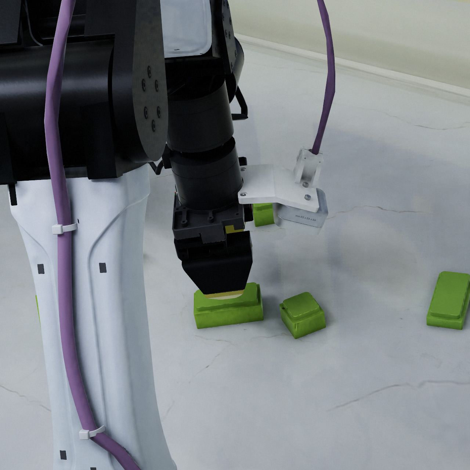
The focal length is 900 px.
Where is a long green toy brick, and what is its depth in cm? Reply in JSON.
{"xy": [452, 303], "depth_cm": 80.8}
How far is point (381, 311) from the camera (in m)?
0.84
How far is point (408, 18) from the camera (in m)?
1.15
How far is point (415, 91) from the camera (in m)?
1.16
